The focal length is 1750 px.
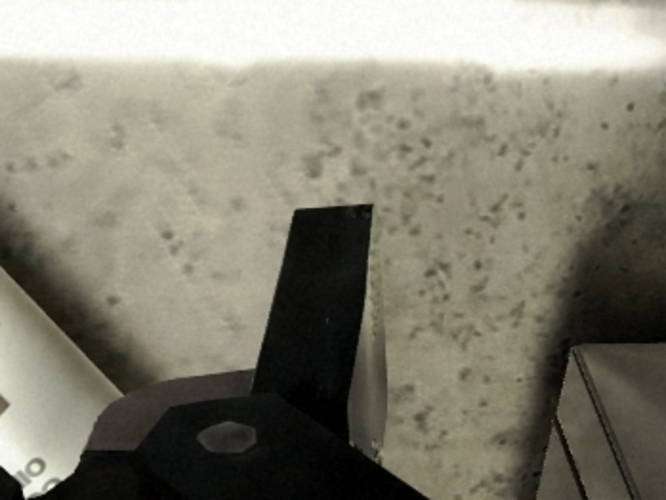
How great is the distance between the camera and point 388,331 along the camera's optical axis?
19.47 inches

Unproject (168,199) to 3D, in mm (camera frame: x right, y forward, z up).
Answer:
(-42, 457, 13)

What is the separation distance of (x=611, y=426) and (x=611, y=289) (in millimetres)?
61

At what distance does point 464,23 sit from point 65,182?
0.109m

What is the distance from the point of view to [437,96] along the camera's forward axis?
0.450 meters

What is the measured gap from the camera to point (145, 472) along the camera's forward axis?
113mm

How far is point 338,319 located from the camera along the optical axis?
0.133 m

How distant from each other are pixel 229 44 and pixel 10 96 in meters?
0.055

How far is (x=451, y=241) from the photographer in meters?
0.479

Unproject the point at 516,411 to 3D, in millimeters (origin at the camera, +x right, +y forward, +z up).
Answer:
(54, 520, -48)

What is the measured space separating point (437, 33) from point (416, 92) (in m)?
0.018

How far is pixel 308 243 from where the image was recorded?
14.7 cm

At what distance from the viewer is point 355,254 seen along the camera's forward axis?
14.4cm

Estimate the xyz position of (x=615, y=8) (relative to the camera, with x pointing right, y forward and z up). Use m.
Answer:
(0.072, 0.442, 0.062)

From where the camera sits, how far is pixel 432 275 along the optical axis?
485mm

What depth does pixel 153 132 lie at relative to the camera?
1.458ft
